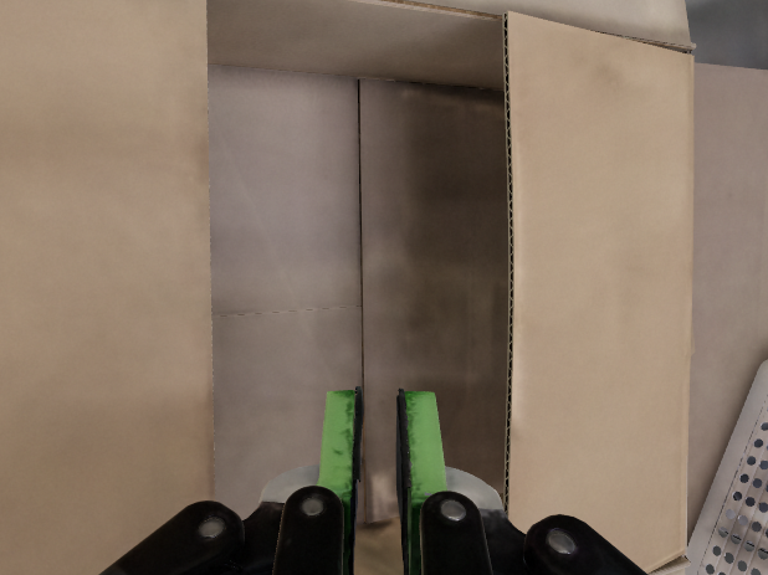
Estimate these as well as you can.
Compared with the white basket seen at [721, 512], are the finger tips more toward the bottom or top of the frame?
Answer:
top
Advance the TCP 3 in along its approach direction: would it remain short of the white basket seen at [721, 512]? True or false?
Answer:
true
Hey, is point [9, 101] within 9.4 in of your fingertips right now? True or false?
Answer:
true
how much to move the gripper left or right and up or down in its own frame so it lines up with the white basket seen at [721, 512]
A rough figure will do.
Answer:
10 in right, then 9 in down
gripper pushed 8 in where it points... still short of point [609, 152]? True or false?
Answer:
false
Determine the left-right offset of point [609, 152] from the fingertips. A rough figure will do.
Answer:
4 in right
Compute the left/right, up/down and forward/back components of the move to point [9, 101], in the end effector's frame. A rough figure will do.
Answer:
4 in left, then 3 in up, then 1 in forward
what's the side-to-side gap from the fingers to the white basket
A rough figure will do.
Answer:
10 in right
